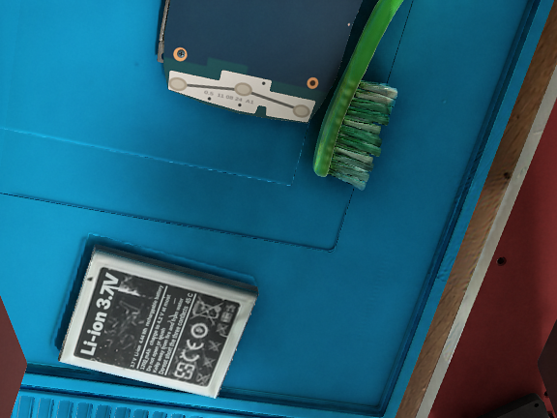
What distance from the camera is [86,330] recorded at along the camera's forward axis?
213mm

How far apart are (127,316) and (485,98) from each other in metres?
0.135

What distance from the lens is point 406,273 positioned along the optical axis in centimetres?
22.9

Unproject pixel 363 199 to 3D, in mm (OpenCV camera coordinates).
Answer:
(28, -3, 216)

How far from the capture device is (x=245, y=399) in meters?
0.235

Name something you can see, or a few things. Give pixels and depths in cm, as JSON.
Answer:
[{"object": "phone battery", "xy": [134, 296], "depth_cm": 21.1}, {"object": "green toothbrush", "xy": [354, 146], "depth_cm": 19.7}]

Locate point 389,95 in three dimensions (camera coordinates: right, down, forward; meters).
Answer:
(0.032, -0.033, 0.192)

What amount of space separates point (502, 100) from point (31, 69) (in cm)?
14.2

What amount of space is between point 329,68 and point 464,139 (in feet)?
0.173

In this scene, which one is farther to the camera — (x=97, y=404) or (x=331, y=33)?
(x=97, y=404)

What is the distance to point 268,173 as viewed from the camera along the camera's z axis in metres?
0.208

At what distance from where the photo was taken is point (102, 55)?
0.188m

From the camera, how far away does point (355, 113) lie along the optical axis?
194 mm

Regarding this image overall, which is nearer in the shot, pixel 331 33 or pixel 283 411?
pixel 331 33

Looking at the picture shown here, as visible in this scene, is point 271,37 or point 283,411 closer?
point 271,37

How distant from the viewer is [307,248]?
220mm

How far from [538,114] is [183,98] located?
12.6 centimetres

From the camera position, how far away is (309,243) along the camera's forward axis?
0.219m
